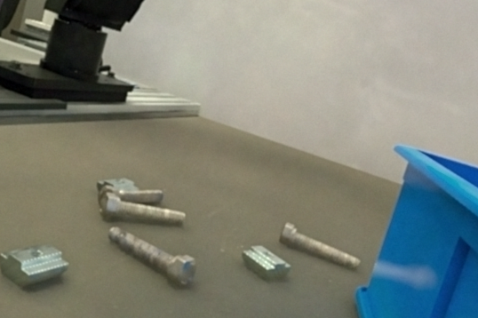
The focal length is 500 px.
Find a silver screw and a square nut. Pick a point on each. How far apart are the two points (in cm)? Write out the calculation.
Silver screw: at (106, 210), depth ≈ 27.4 cm
Square nut: at (258, 260), depth ≈ 26.2 cm
Gap across the image ≈ 8.5 cm
Depth gap = 27.4 - 26.2 = 1.2 cm
Total distance = √(gap across the image² + depth gap²) = √(8.5² + 1.2²) = 8.6 cm
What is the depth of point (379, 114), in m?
0.770
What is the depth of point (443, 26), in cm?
73.6
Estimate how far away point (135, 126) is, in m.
0.564
